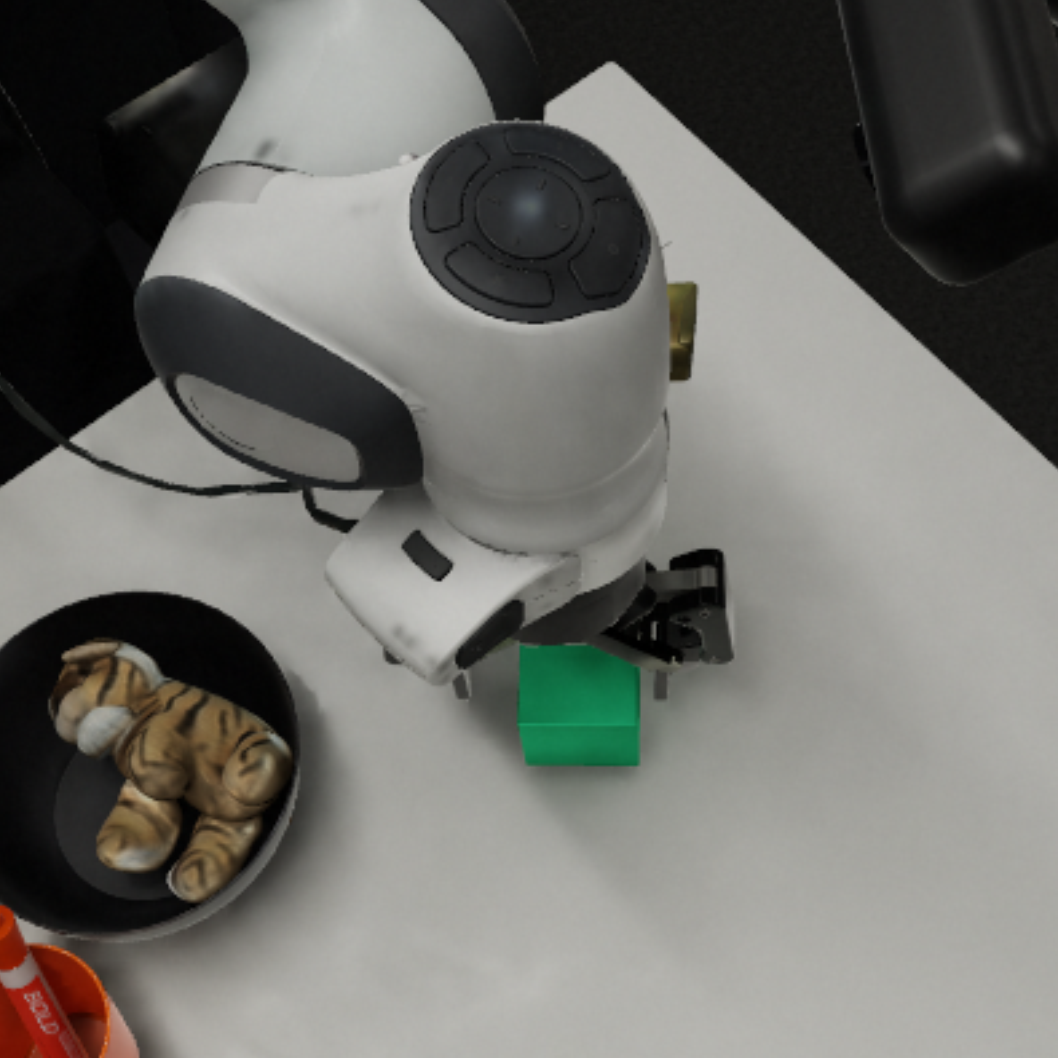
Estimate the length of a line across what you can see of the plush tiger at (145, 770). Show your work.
Actual span ≈ 11.4 cm
Opposite edges: (48, 715), (259, 835)
Span in pixels = sqrt((259 - 48)^2 + (835 - 715)^2) = 243 px
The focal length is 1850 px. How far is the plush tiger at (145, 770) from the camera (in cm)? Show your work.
Depth = focal length * actual span / span in pixels = 1850 * 11.4 / 243 = 86.8 cm
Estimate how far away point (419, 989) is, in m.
0.847
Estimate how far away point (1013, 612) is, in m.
0.870
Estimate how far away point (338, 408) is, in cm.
57.7
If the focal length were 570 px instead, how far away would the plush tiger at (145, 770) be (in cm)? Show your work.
Depth = focal length * actual span / span in pixels = 570 * 11.4 / 243 = 26.7 cm
